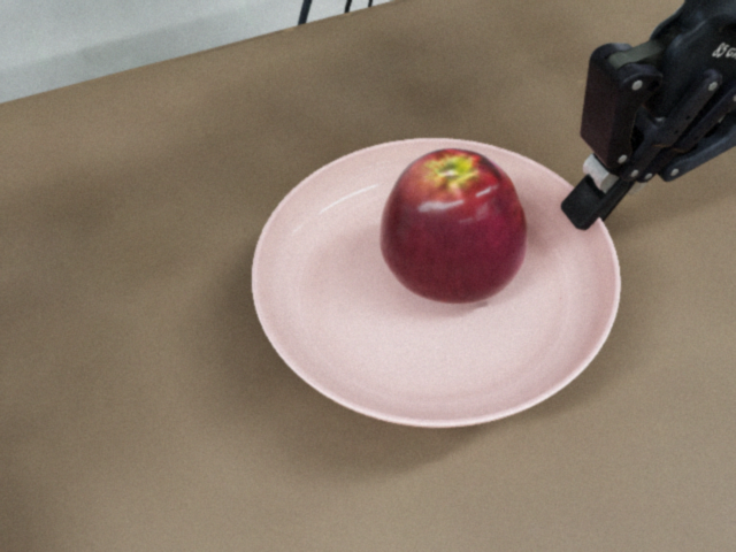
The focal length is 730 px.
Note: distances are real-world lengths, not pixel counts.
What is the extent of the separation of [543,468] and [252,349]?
0.180m

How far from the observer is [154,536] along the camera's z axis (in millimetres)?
378

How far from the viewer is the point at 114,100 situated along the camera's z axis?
585 mm

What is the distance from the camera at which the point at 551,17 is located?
2.042 ft

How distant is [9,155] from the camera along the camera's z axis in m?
0.552

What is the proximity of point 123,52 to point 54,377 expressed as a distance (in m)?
0.987

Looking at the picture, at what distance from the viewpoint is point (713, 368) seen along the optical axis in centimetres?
41.9

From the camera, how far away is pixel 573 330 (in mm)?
388

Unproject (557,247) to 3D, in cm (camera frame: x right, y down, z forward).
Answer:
(11.0, -1.6, 42.6)

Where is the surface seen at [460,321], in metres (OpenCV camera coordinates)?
(0.051, 0.025, 0.402)

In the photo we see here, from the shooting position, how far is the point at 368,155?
0.456m

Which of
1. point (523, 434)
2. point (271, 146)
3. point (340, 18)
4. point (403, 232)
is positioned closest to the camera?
point (403, 232)

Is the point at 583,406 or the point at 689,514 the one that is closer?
the point at 689,514

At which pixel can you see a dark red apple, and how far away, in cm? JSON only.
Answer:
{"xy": [445, 220], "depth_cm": 35.2}

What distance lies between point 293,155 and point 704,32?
0.293m

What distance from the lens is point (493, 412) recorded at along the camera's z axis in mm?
354

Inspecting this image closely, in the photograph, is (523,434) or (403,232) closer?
(403,232)

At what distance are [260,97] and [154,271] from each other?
0.586 ft
